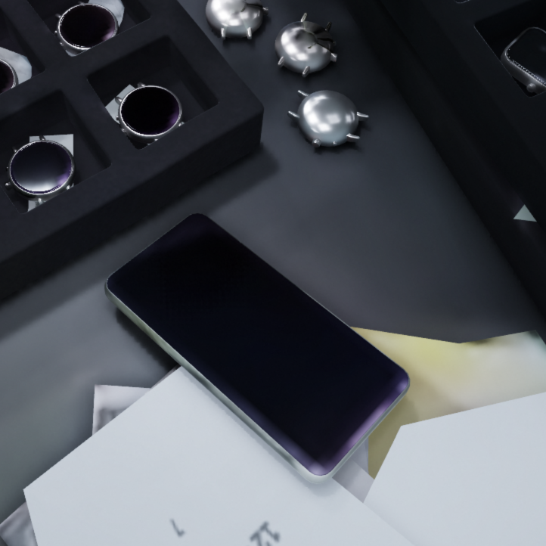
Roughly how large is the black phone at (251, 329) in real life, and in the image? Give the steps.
True span: about 16.3 cm
Edges: (154, 241), (368, 436)
Span in the image = sqrt((368 - 154)^2 + (436 - 241)^2) = 290 px
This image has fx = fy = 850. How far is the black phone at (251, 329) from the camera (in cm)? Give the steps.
Distance = focal length * true span / span in the image = 850 * 16.3 / 290 = 47.8 cm
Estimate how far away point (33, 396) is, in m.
0.466
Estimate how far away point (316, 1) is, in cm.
59.8
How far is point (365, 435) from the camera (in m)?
0.433
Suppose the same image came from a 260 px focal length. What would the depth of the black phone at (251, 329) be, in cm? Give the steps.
Distance = focal length * true span / span in the image = 260 * 16.3 / 290 = 14.6 cm
